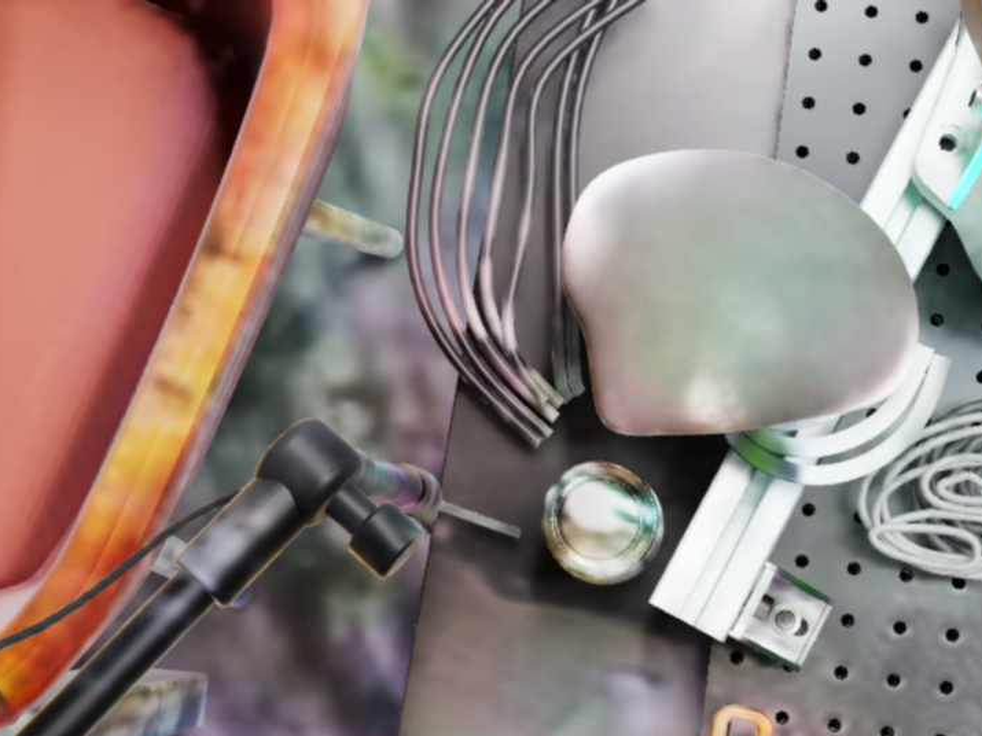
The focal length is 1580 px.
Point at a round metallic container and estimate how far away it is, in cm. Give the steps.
Pixel: (604, 511)
Edges: (560, 564), (644, 480)
Apparent size = sqrt((644 - 560)^2 + (564 - 480)^2) = 119 px
True size ≈ 5.5 cm
Distance = focal length * true size / apparent size = 1580 * 5.5 / 119 = 73.0 cm
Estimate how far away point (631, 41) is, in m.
0.816
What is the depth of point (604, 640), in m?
0.786
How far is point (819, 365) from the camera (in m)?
0.695
